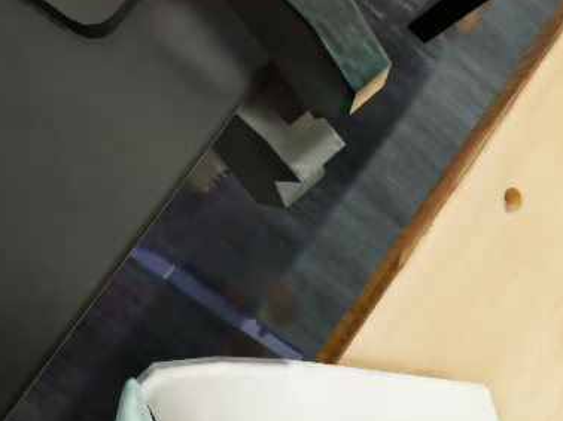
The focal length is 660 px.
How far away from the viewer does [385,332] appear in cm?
25.2

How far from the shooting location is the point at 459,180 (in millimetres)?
270

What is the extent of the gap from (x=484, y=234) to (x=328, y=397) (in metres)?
0.110

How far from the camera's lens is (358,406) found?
0.673ft

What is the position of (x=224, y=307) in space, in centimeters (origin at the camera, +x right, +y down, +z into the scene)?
(-8.3, 14.0, 97.1)

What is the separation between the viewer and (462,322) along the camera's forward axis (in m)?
0.262

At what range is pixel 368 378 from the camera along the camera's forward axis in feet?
0.669

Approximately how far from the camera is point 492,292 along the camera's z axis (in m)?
0.268

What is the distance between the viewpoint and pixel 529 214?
0.277 m

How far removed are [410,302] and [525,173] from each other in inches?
3.08

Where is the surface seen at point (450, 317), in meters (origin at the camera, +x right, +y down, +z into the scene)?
(0.067, 0.042, 0.261)

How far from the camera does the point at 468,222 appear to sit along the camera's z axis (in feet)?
0.879

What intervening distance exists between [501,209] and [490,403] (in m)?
0.079

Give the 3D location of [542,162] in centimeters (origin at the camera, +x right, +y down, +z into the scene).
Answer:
(11.3, -2.1, 28.2)

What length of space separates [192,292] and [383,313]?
731 mm

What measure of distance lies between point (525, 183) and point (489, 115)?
0.124 ft

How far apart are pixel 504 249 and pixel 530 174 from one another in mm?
36

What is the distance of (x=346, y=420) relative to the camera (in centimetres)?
20.4
